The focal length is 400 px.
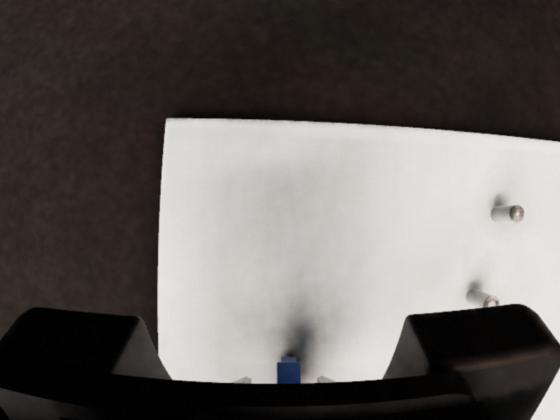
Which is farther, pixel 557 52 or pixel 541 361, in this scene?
pixel 557 52

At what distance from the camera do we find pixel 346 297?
0.558ft

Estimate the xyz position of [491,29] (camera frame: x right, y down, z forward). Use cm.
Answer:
(11.1, -9.3, 17.7)

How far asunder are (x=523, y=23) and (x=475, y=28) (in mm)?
34

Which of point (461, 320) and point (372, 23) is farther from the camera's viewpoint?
point (372, 23)

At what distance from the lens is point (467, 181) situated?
6.67 inches

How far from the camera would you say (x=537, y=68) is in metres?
0.176

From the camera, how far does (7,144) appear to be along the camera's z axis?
0.181 metres

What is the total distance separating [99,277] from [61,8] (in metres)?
0.147

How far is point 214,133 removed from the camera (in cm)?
17.2

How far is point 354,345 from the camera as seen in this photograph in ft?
0.556

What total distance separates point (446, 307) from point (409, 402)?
5.89 inches

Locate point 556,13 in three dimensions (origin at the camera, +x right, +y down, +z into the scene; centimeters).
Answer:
(16.1, -11.3, 17.6)

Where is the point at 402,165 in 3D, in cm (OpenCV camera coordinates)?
(5.3, -1.9, 17.0)

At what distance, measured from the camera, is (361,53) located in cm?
17.8

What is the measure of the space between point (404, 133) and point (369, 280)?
0.218 ft

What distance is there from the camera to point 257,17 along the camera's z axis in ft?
0.587

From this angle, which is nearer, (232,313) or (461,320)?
(461,320)

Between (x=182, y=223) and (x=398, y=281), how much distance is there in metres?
0.097

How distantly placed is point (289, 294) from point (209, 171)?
6.3 cm

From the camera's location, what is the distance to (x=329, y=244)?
0.559 feet
